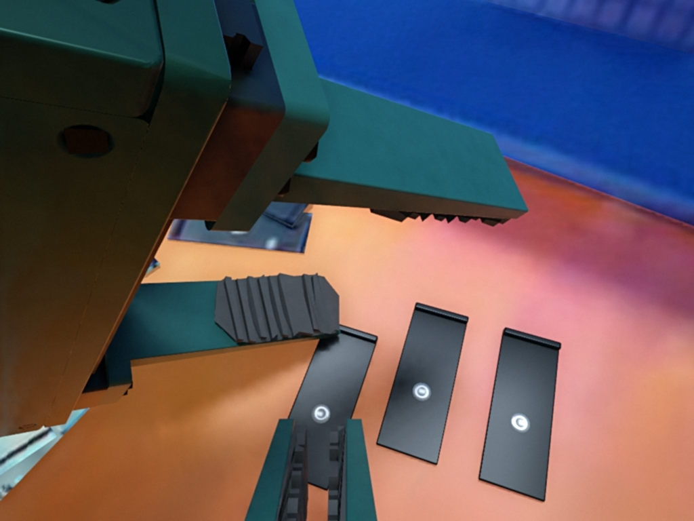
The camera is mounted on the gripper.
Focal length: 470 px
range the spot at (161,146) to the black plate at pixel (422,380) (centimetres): 15
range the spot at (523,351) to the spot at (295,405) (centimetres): 9
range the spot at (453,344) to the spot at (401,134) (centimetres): 11
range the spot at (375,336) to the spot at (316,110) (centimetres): 14
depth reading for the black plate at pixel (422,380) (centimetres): 18
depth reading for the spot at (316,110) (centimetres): 5
